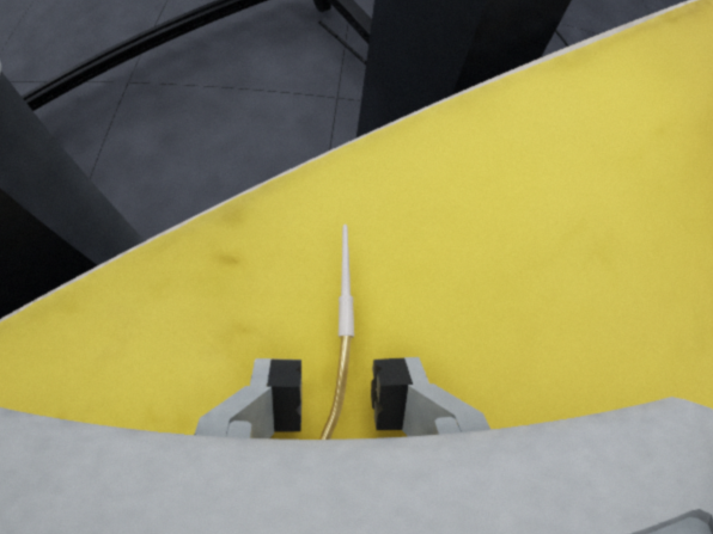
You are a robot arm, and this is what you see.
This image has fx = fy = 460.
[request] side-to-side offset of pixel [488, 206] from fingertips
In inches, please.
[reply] 2.6 in to the right, more or less.
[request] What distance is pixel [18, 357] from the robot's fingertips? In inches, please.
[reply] Estimated at 5.1 in.
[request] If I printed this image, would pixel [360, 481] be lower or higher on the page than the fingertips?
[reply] Pixel [360, 481] is lower in the image.
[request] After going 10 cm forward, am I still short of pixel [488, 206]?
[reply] no
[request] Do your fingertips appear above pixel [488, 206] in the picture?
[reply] No.
